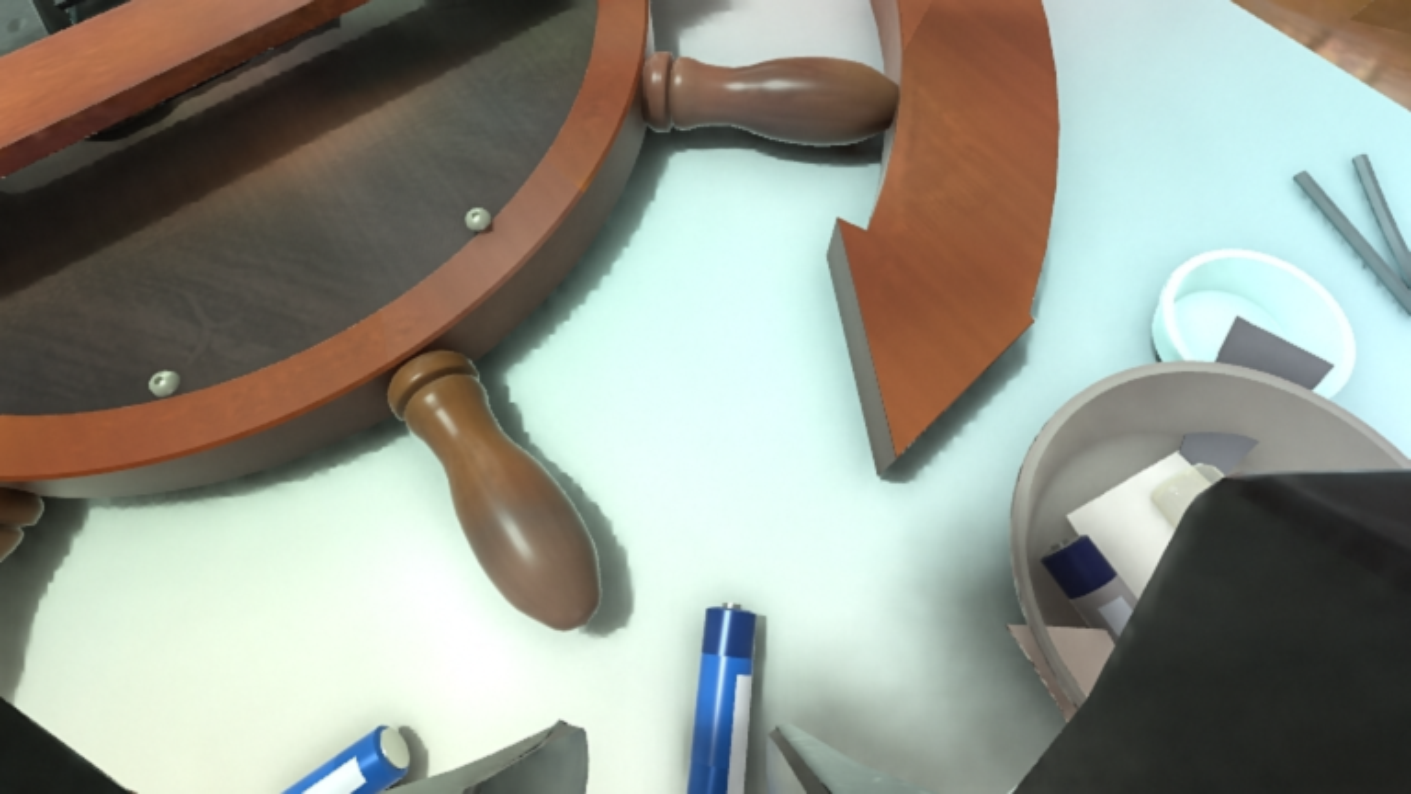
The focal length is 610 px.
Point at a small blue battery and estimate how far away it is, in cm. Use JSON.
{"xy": [711, 765], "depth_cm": 14.9}
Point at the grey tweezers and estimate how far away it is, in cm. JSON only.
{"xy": [1369, 177], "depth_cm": 21.8}
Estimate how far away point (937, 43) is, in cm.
21.7
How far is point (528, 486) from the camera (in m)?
0.162
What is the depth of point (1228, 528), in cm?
1.6
